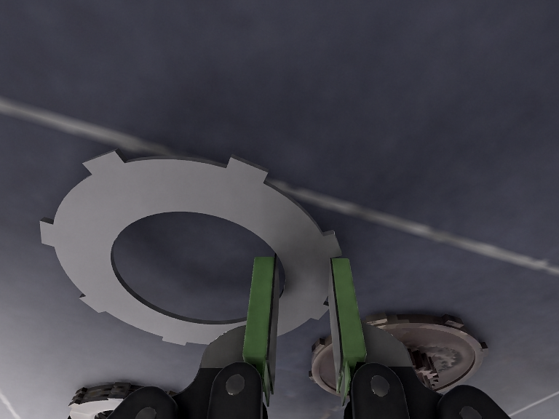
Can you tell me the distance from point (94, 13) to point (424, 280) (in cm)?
16.3

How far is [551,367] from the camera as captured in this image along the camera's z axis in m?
0.183

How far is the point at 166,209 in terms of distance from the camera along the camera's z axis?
9.0cm

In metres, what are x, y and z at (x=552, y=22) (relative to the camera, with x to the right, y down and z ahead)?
(0.075, -0.051, 0.072)

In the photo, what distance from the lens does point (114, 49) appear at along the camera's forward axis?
0.280 ft

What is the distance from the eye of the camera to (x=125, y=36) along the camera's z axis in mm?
83

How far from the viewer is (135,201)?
8.8 cm

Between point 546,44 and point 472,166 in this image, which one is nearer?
point 546,44

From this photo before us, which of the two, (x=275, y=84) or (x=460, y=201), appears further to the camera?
(x=460, y=201)

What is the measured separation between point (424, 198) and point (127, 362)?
219 millimetres

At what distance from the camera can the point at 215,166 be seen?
0.079 metres

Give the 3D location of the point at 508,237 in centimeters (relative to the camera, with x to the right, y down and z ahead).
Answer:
(10.1, 1.2, 11.7)

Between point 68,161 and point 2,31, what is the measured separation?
0.041m

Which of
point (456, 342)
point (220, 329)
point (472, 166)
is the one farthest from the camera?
point (456, 342)

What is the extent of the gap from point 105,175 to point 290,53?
0.064 m

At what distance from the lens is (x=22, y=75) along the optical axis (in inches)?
3.61

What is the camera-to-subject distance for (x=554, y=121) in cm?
8.7
